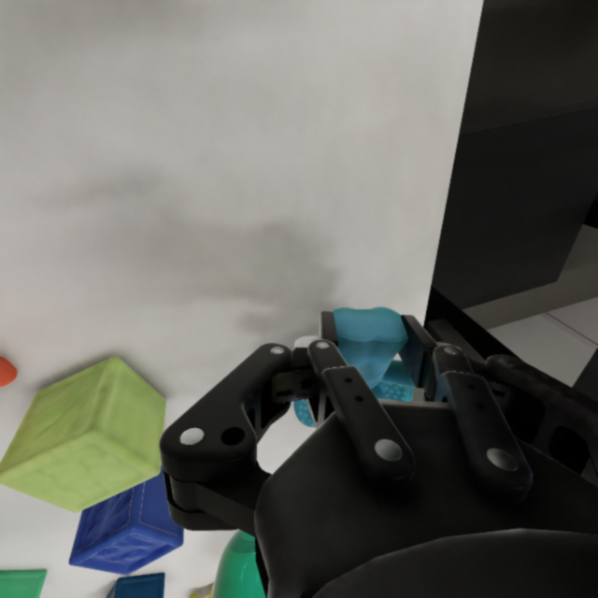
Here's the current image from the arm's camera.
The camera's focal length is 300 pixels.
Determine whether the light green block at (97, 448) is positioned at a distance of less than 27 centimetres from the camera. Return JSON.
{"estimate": true}

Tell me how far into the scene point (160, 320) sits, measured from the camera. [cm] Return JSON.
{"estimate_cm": 18.3}

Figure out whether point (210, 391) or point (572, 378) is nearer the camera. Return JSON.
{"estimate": "point (210, 391)"}

